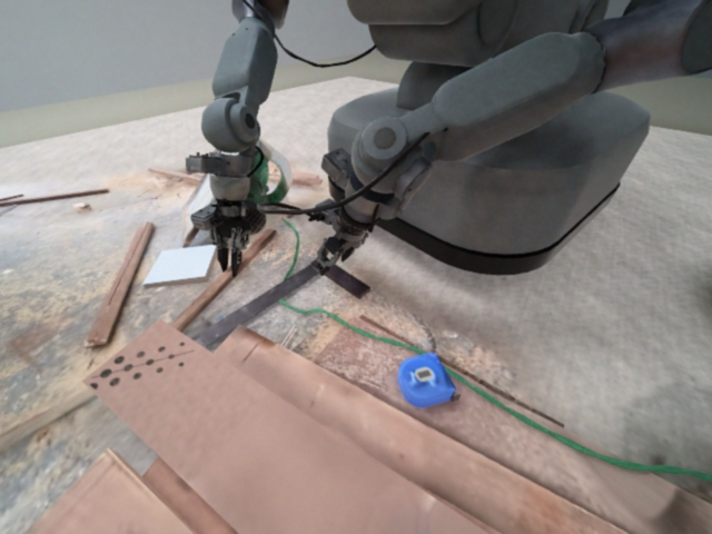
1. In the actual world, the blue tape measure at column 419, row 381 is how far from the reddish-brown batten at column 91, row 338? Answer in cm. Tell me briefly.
approx 58.1 cm
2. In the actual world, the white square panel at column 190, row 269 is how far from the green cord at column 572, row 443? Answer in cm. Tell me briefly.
approx 71.7 cm
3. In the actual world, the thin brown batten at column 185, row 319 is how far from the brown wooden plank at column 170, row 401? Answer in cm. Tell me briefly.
approx 23.1 cm
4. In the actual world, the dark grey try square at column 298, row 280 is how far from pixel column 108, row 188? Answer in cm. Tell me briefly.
approx 85.1 cm
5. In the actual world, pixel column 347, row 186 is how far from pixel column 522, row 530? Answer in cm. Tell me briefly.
approx 43.6 cm
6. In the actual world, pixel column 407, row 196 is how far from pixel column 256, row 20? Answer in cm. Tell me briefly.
approx 52.8 cm
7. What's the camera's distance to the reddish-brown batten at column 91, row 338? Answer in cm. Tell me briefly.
Close to 52.1 cm.
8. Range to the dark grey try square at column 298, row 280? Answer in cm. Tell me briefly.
About 63.8 cm.
